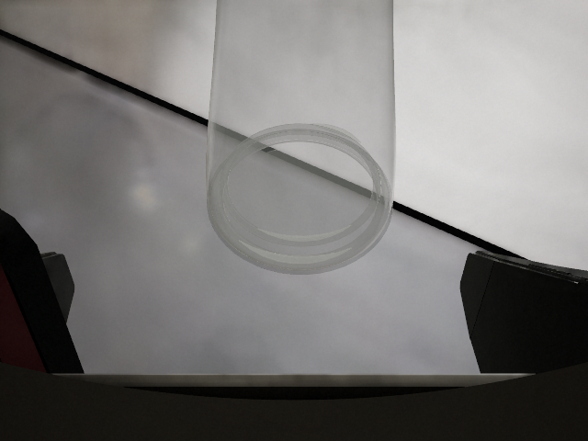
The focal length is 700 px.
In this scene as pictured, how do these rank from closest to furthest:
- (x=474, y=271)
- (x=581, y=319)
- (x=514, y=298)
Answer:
(x=581, y=319) < (x=514, y=298) < (x=474, y=271)

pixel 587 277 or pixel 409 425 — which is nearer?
pixel 409 425

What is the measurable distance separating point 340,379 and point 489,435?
0.015m

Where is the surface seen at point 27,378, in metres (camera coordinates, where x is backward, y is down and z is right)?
(-0.017, 0.004, -0.006)

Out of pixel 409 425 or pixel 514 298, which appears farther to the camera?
pixel 514 298

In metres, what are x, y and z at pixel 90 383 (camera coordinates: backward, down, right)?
(-0.017, 0.004, -0.005)

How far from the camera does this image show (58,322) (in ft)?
0.134

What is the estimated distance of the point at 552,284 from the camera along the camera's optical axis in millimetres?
107

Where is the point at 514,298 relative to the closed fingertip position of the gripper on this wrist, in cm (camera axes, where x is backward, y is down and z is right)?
(2.7, 0.8, 4.5)

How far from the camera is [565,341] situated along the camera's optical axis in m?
0.103

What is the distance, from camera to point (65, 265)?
153 millimetres

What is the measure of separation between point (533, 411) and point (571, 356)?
3.59 inches

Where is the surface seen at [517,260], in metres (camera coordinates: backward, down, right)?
(-0.129, 0.007, 0.041)

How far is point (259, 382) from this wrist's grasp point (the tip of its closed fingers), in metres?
0.118

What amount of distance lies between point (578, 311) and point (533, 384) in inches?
3.50

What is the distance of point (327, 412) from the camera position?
18 millimetres

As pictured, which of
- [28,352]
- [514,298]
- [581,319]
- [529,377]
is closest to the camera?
[529,377]

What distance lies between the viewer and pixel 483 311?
0.140 metres

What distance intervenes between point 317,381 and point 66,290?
131 millimetres

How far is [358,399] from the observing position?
17mm

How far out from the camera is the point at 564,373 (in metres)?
0.017

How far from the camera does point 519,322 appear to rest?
0.121 metres

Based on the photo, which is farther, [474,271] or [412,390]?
[474,271]

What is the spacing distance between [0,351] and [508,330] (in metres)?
0.107
